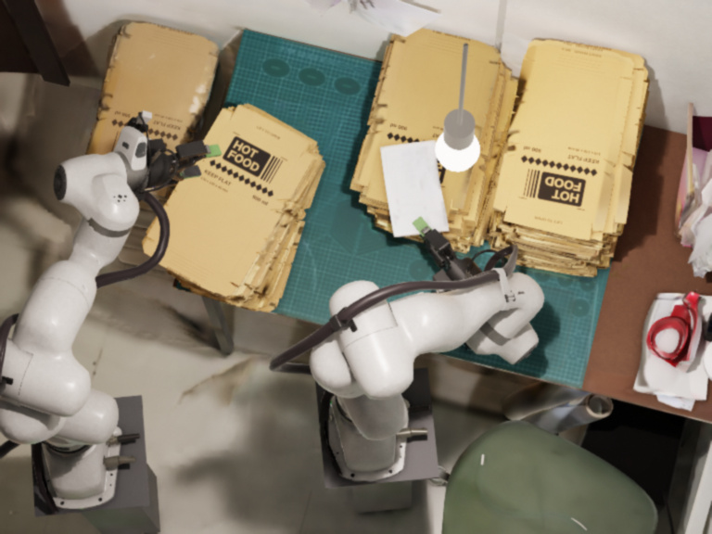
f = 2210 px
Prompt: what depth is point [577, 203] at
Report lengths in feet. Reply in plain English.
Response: Close to 14.3 ft.

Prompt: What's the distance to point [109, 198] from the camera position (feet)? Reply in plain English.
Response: It's about 13.7 ft away.

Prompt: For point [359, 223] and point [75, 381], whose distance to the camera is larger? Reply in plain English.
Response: Farther: point [359, 223]

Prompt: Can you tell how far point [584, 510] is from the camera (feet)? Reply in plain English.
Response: 16.0 ft.

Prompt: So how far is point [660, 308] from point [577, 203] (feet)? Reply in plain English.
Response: approx 1.5 ft

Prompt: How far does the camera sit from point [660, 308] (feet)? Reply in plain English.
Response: 15.4 ft from the camera.

